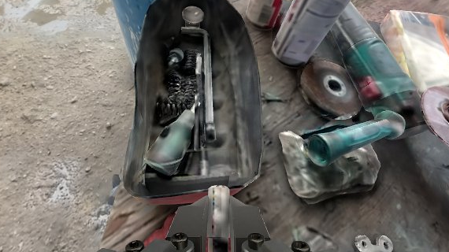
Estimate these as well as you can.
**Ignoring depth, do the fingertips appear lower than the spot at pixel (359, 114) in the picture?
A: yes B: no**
A

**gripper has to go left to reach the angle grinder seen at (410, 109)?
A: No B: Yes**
A

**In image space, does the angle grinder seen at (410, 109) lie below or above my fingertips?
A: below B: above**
B

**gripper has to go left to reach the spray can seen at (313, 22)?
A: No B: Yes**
A

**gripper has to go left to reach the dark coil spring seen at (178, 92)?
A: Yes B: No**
A

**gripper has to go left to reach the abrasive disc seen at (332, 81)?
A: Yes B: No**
B

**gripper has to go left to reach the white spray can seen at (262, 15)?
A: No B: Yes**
A

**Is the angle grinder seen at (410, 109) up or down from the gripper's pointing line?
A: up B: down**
A

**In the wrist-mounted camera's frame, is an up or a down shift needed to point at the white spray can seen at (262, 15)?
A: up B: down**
A

